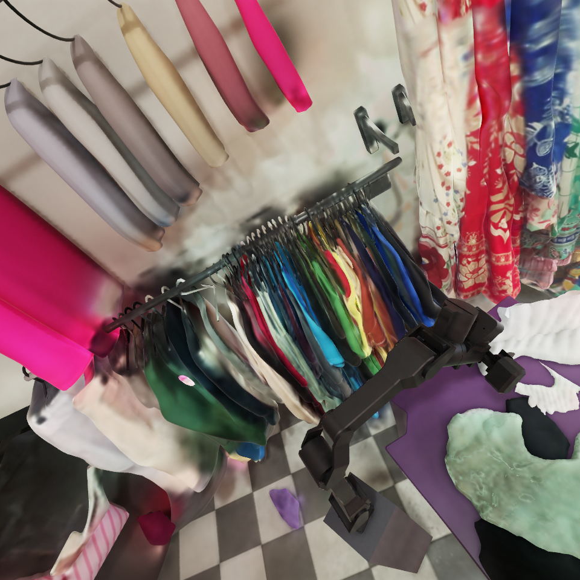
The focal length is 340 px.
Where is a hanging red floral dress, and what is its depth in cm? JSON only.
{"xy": [476, 125], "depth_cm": 77.2}
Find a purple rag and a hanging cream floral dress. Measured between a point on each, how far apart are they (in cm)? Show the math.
Purple rag: pixel (292, 507), depth ≈ 158.9 cm
Hanging cream floral dress: pixel (425, 90), depth ≈ 75.4 cm
Difference in the image plane ≈ 149.7 cm
Depth difference = 158.9 − 75.4 = 83.5 cm
Straight-line distance = √(difference in the image plane² + depth difference²) = √(149.7² + 83.5²) = 171.4 cm
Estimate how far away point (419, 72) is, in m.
0.730
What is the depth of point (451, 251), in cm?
108.1
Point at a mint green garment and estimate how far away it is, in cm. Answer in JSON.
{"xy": [538, 501], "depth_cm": 71.4}
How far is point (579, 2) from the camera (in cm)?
55.2
